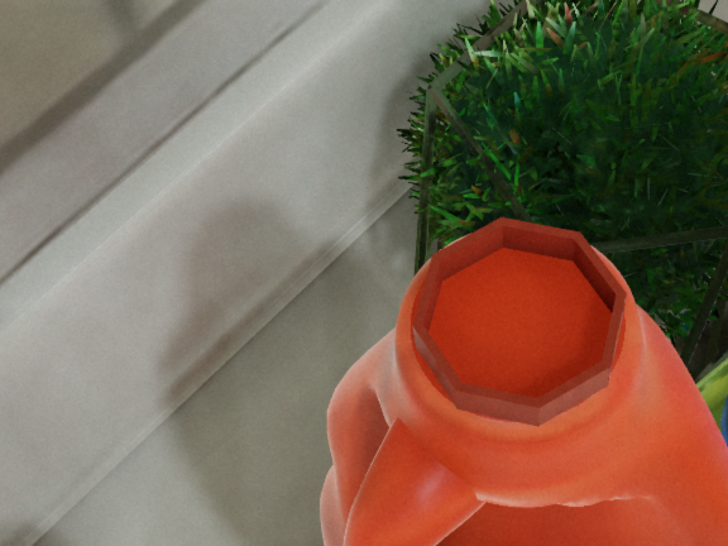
Input: Give an estimate of the distance between the point at (533, 238) and the green plant ball at (655, 111). [centimeters] Tell me briefly.
Output: Best guess: 20 centimetres.
Input: What is the distance between the camera and the green plant ball at (655, 111), in centimeters? Tell me briefly.
Output: Maybe 42 centimetres.
Input: What is the depth value of the point at (568, 503), in centimeters? Tell me briefly.
Output: Somewhere near 24 centimetres.
